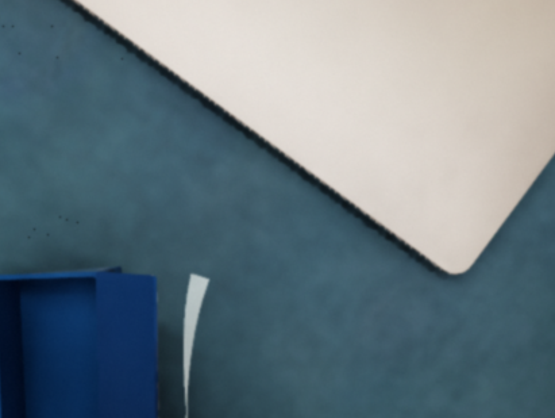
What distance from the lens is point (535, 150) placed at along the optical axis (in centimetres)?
27.6

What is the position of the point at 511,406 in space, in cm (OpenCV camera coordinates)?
(12.6, 11.3, 26.8)

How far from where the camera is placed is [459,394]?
26.4 centimetres

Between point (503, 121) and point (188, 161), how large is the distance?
0.515 ft

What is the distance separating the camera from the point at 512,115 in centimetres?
27.5

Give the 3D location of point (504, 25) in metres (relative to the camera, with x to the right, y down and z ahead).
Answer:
(0.104, -0.080, 0.279)

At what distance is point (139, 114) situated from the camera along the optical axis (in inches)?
9.96

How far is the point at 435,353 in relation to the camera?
26.5 cm

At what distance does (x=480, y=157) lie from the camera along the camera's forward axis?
270mm

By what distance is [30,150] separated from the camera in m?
0.240

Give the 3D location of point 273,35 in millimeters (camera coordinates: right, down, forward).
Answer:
(-6, -76, 259)

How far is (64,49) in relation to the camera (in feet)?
0.822

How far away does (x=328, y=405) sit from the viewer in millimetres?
250
